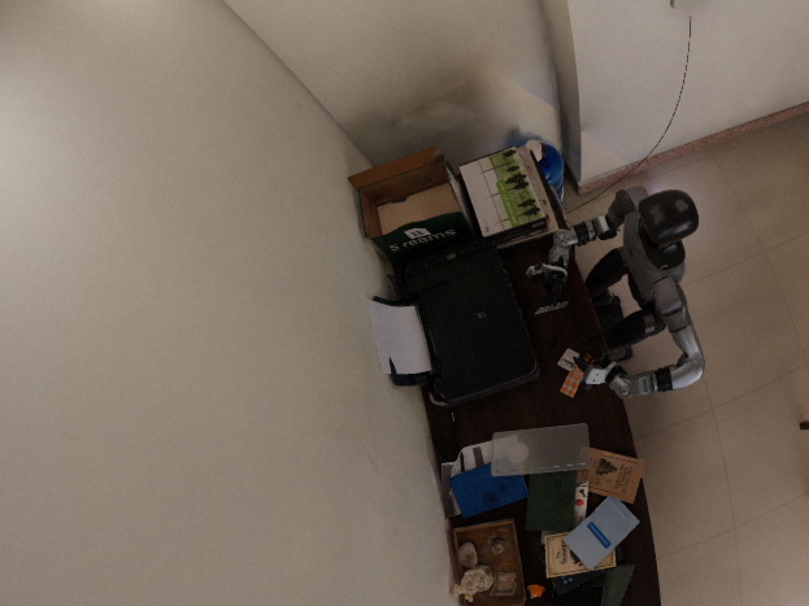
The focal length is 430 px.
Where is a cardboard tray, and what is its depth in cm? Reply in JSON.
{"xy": [503, 561], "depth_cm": 110.3}
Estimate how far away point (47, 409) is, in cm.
34.2
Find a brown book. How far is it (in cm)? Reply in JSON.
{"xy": [599, 476], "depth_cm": 104.5}
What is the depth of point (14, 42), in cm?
38.0
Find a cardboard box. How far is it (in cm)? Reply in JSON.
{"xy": [457, 230], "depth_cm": 132.7}
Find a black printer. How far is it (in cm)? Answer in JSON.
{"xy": [473, 331], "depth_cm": 119.7}
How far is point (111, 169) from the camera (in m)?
0.513
